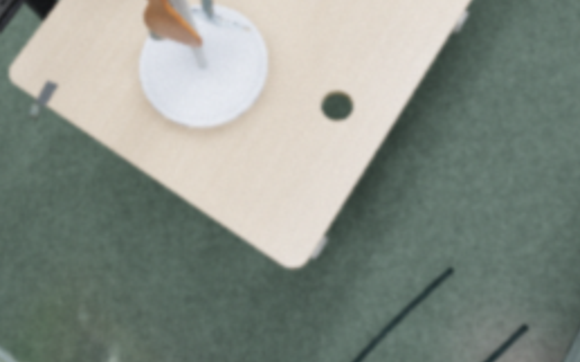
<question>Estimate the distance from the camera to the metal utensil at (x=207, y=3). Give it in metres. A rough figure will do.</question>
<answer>0.9 m</answer>
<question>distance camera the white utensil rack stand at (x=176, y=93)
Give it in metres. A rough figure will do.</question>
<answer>1.0 m</answer>
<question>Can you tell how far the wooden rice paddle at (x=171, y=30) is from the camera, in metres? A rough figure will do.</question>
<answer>0.8 m</answer>
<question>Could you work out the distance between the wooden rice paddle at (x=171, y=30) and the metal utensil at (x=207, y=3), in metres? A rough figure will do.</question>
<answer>0.1 m</answer>
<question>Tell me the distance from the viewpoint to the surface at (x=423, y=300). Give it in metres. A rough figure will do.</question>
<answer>1.6 m</answer>
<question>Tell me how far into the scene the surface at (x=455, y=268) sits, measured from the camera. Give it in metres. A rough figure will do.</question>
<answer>1.6 m</answer>
